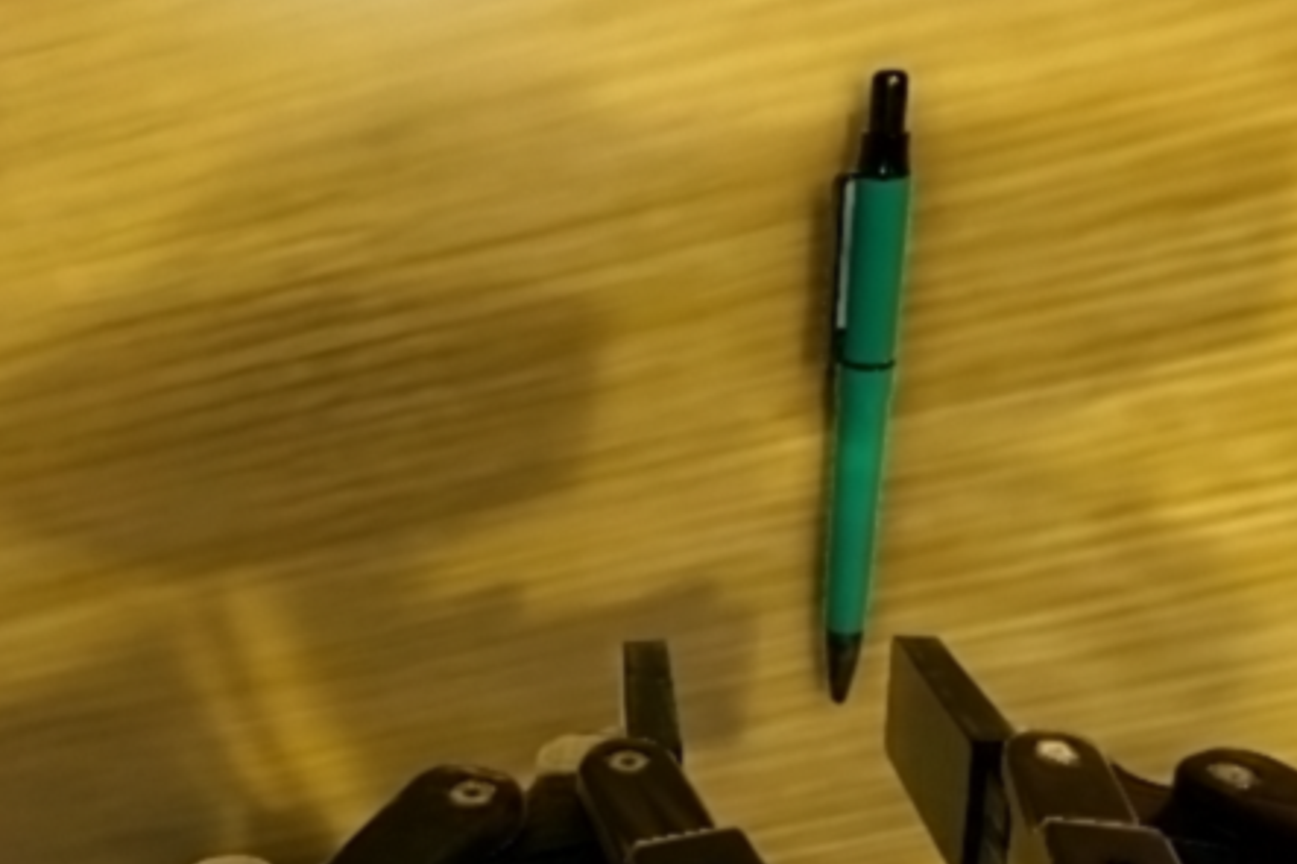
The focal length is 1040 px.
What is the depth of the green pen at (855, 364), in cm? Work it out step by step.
True size ≈ 13.1 cm
Endpoints: (827, 682), (882, 70)
Size in the image = √((882 - 827)² + (682 - 70)²) = 614 px
Distance = focal length · true size / size in the image = 1040 · 13.1 / 614 = 22.2 cm
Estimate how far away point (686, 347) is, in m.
0.215
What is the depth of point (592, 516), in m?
0.232
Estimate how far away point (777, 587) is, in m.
0.242
